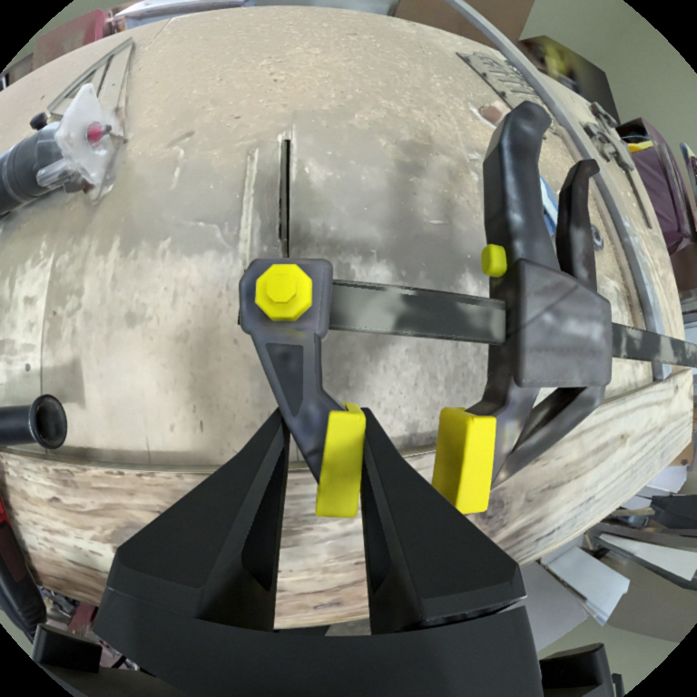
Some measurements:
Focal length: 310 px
Give the depth of the long grey metal bar at (648, 292) relative to the camera. In centimetres, please. Use a full sentence.
The distance from the camera to the long grey metal bar at (648, 292) is 28.8 cm.
Depth of the white board at (585, 582) from the viewer, in centimetres? Use a full sentence.
Measured from the camera, the white board at (585, 582) is 95.3 cm away.
Guess how far point (99, 525) is from the lens. In centimetres, please. Tell me briefly.
The photo places point (99, 525) at a depth of 15.0 cm.
Guess how far the flat ridged ornament at (491, 74) is from the lens. In centimetres, please. Use a full sentence.
The flat ridged ornament at (491, 74) is at a depth of 30.6 cm.
